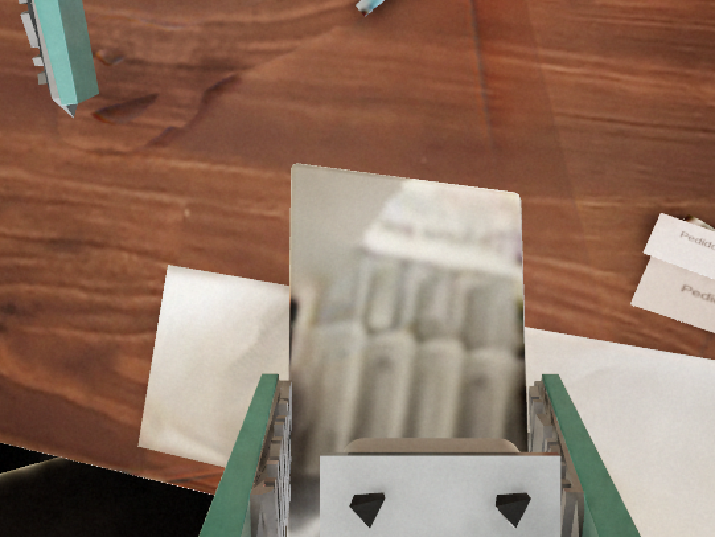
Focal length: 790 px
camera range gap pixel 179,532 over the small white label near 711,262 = 45.2 centimeters.
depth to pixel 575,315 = 37.4 centimeters.
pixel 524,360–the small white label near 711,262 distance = 20.9 centimeters.
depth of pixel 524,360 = 18.7 centimeters.
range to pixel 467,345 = 18.7 centimeters.
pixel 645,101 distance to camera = 37.0 centimeters.
